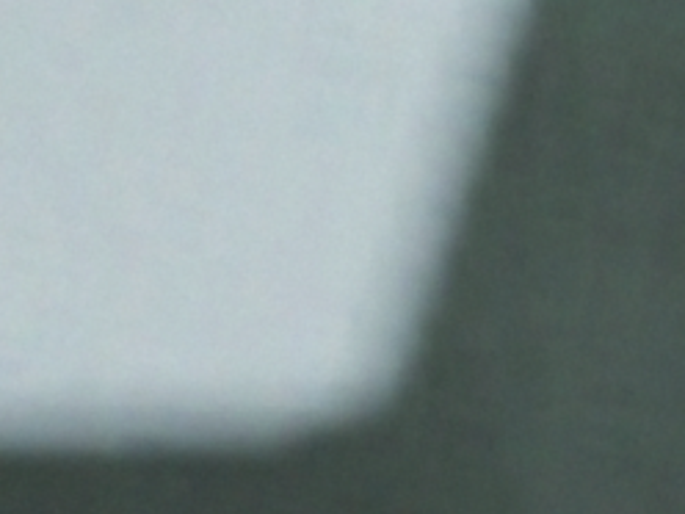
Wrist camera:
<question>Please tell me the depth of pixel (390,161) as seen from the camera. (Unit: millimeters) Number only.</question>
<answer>100</answer>
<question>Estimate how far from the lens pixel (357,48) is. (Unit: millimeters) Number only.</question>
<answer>99</answer>
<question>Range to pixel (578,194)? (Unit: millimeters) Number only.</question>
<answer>99</answer>
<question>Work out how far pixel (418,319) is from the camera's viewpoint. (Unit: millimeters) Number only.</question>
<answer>101</answer>
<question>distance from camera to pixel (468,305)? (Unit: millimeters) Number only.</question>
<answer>100</answer>
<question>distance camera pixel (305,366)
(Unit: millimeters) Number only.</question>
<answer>102</answer>
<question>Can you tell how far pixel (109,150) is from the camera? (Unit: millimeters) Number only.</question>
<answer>101</answer>
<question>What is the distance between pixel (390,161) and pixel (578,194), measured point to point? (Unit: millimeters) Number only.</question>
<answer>9</answer>
